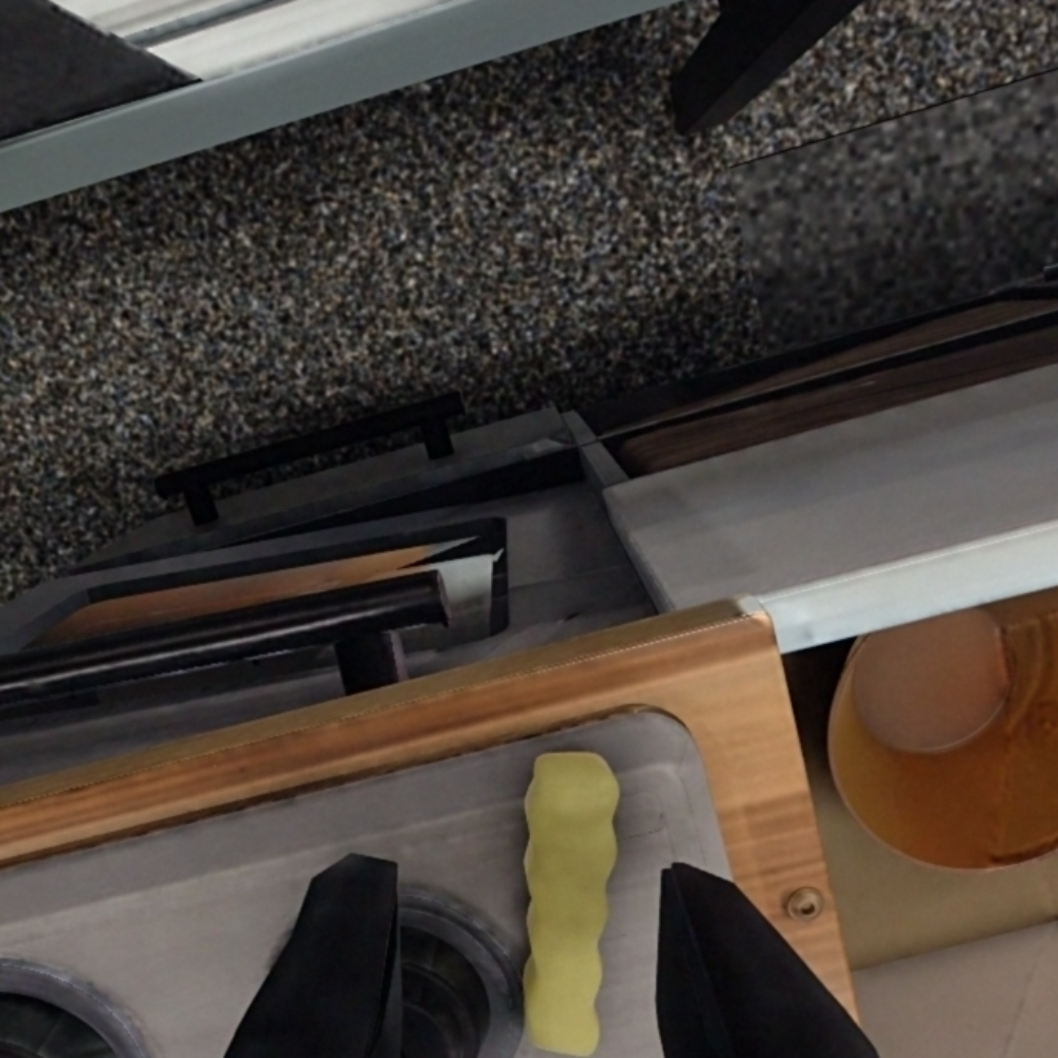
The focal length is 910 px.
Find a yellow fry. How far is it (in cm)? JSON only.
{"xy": [572, 830], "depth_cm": 15.0}
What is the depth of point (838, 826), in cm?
27.6
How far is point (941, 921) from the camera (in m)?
0.285
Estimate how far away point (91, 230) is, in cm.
66.6
